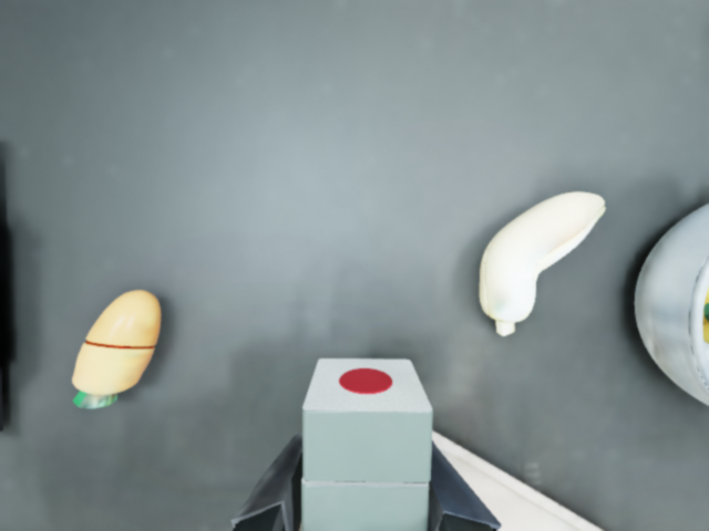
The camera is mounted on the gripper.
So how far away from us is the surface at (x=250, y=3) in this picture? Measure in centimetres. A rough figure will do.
The depth is 17 centimetres.
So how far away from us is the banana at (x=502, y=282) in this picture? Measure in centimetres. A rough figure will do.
The depth is 15 centimetres.
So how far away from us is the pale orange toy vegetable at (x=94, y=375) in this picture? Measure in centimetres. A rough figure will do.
The depth is 15 centimetres.
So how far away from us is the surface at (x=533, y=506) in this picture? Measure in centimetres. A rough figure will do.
The depth is 19 centimetres.
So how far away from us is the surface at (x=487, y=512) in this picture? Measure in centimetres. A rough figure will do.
The depth is 8 centimetres.
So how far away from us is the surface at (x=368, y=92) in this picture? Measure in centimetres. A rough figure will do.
The depth is 17 centimetres.
